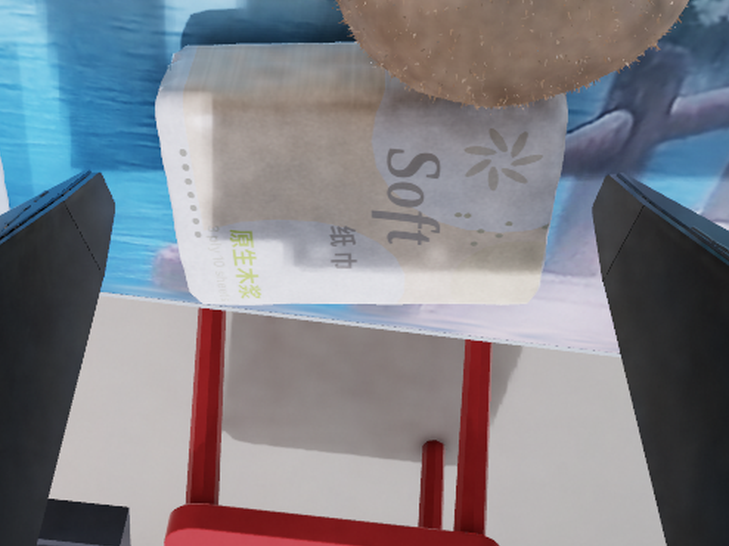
The lateral offset of pixel 601,84 from the gripper fingertips is 44mm right.
The approach-axis offset between the TCP and pixel 120,98 is 16mm.
For the fingertips to be even with pixel 601,84, the arm must advance 16mm.
Seen from the wrist camera, pixel 120,98 is offset from the fingertips by 42mm left.
